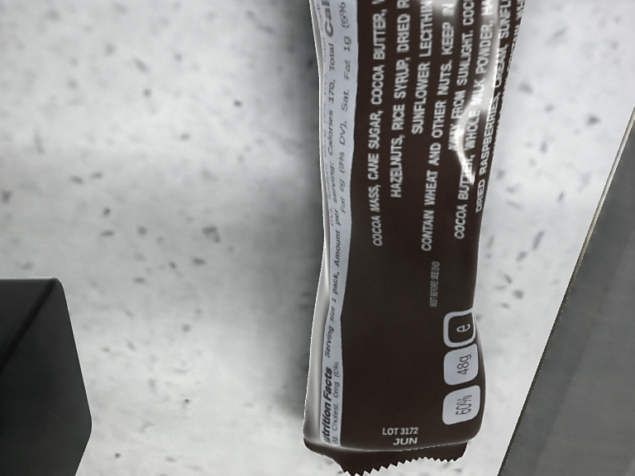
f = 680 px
Gripper tips nearest to pixel (162, 452) or the brown snack bar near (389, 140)?
the brown snack bar
how far to pixel (156, 9) from the fingertips
Roughly is fine.
7 centimetres
Advance the TCP 10 centimetres along its approach direction: would it remain short of pixel (260, 169)?
no
Is pixel (260, 169) right of the gripper or left of it?
left
